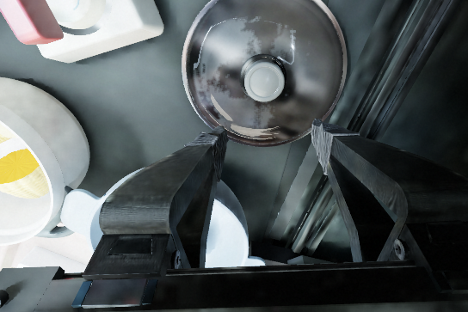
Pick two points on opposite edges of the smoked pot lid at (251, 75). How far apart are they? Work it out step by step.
True size ≈ 11.8 cm
Edge pixels: (205, 122), (324, 3)
Size in the image = √((324 - 205)² + (122 - 3)²) = 168 px
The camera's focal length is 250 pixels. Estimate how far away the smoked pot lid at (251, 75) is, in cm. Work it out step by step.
Depth = focal length · true size / size in the image = 250 · 11.8 / 168 = 17.6 cm
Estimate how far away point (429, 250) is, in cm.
6.0
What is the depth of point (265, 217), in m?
0.25
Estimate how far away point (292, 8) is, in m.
0.16
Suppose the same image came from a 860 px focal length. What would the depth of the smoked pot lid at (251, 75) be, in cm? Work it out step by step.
Depth = focal length · true size / size in the image = 860 · 11.8 / 168 = 60.4 cm
